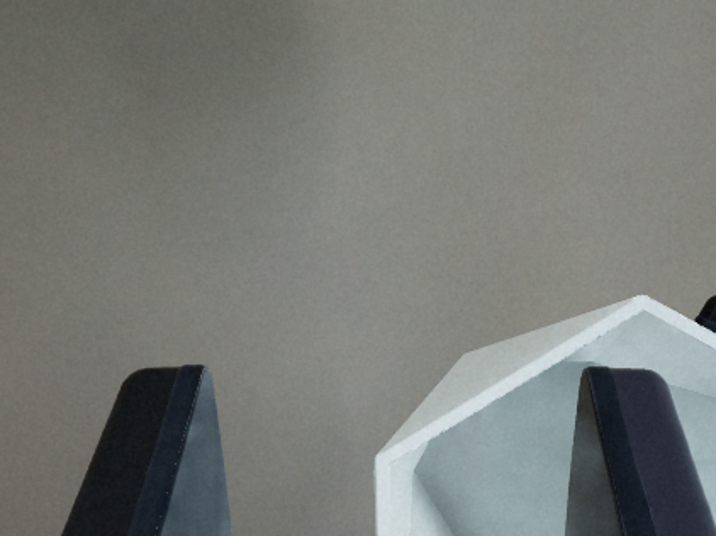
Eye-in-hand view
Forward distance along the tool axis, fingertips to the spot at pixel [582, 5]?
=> About 11.5 inches
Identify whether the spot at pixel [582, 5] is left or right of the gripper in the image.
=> Right
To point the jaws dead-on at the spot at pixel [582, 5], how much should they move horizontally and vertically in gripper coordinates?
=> 2.4 inches right, then 1.3 inches down
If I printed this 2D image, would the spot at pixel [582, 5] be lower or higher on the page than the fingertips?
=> Higher
